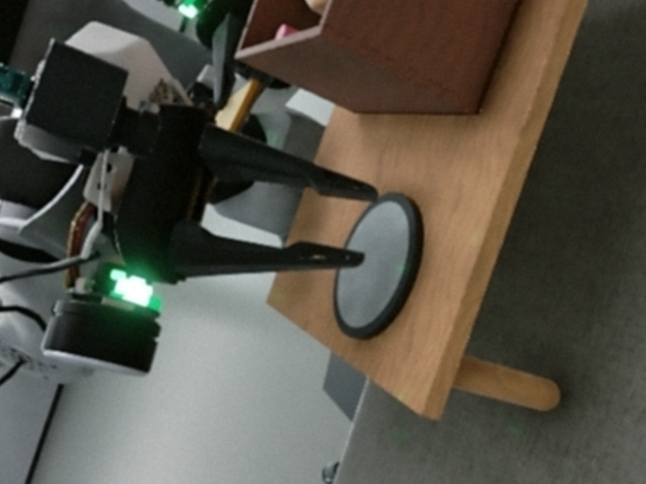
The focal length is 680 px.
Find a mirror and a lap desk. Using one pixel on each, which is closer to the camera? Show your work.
Mirror: pixel (386, 221), depth ≈ 31.8 cm
Lap desk: pixel (465, 224), depth ≈ 27.0 cm
Depths: 27.0 < 31.8
Closer to the camera: lap desk
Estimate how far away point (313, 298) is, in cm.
37.6
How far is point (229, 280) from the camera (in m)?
2.103
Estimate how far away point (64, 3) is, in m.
0.486
